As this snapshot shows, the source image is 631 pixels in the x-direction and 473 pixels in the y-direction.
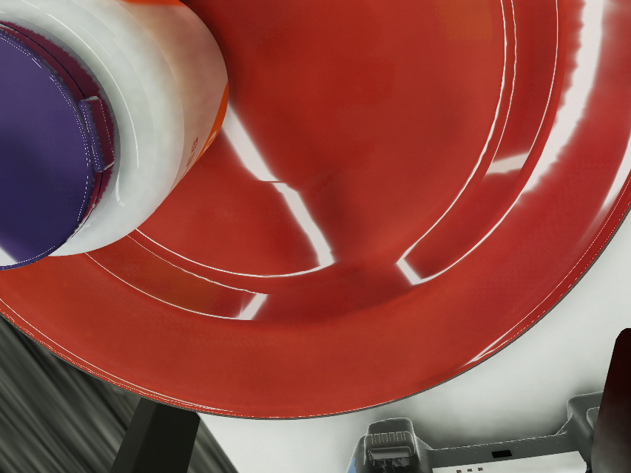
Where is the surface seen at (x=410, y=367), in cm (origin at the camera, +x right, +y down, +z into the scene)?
(3.7, 5.0, 22.9)

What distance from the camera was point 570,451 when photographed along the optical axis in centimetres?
23.8

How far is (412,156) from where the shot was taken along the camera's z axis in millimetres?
218

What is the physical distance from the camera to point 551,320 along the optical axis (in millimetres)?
245

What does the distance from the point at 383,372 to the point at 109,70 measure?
0.510 ft

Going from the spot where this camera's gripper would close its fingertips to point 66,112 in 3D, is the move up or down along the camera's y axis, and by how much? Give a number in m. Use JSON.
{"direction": "up", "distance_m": 0.036}

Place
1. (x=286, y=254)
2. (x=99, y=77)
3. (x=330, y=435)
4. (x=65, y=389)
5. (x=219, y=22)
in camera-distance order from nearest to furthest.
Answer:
(x=99, y=77), (x=219, y=22), (x=286, y=254), (x=330, y=435), (x=65, y=389)

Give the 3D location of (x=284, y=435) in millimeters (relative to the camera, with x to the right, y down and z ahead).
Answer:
(-14, 88, 264)

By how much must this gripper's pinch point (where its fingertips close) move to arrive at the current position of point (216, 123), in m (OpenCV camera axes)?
(-0.022, -0.050, 0.106)

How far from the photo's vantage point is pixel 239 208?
0.734 feet

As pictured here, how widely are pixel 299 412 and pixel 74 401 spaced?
40.37 inches

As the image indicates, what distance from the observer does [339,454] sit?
268 mm

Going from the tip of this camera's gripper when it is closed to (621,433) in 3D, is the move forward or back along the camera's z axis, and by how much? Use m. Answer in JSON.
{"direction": "back", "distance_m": 0.017}

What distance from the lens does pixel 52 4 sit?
117mm

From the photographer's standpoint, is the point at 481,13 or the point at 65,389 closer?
the point at 481,13

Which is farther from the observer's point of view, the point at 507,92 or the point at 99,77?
the point at 507,92

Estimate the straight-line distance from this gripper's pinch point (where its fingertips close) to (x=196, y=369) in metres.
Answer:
0.16

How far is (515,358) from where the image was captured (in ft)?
0.82

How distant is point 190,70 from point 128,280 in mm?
102

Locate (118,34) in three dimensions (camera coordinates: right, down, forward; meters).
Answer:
(-0.040, -0.041, 0.121)

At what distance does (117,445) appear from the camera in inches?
45.61

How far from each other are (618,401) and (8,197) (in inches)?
4.00

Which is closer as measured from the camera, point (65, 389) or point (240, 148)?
point (240, 148)

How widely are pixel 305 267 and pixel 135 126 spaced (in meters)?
0.12

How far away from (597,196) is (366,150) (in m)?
0.08

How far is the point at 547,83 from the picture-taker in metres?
0.20

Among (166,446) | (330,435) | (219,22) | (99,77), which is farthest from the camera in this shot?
(166,446)
